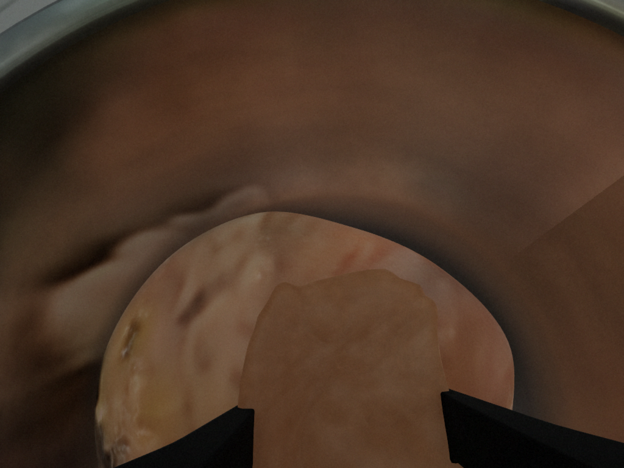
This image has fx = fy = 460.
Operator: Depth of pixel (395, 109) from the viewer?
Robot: 113 mm
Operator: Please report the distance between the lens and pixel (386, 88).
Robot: 109 mm
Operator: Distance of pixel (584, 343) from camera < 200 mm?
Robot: yes
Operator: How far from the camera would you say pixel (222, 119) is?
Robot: 110 mm
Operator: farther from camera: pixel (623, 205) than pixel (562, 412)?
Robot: no
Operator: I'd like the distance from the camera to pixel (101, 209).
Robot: 105 mm
